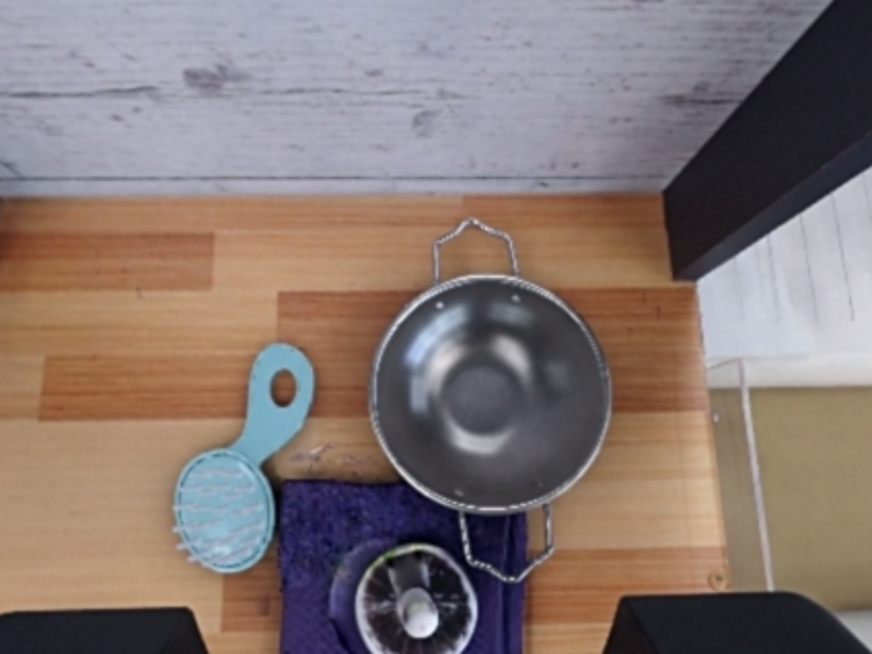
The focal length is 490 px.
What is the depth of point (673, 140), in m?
0.211
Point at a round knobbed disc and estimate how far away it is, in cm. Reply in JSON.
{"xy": [424, 618], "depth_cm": 17.1}
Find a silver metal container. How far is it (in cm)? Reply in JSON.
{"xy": [515, 354], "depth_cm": 22.9}
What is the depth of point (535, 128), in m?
0.200
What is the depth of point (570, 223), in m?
0.246
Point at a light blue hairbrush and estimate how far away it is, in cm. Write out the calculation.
Pixel: (223, 484)
Endpoints: (207, 567), (274, 343)
Size in pixels = sqrt((274 - 207)^2 + (567 - 343)^2) = 234 px
Physical size ≈ 9.8 cm
Distance = focal length * physical size / size in pixels = 490 * 9.8 / 234 = 20.5 cm
